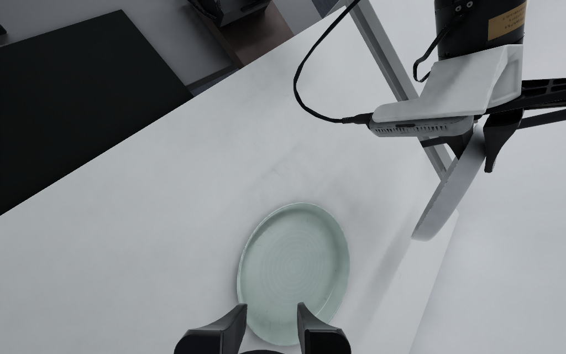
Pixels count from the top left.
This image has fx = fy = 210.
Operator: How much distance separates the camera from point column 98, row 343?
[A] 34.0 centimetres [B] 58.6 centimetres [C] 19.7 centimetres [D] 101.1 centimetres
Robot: C
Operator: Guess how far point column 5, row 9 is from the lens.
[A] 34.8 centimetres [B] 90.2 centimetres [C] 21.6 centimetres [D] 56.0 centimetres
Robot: C
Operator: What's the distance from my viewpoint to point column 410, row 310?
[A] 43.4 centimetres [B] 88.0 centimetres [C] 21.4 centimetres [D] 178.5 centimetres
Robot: A
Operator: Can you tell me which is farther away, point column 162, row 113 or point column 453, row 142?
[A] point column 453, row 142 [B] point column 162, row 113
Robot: B
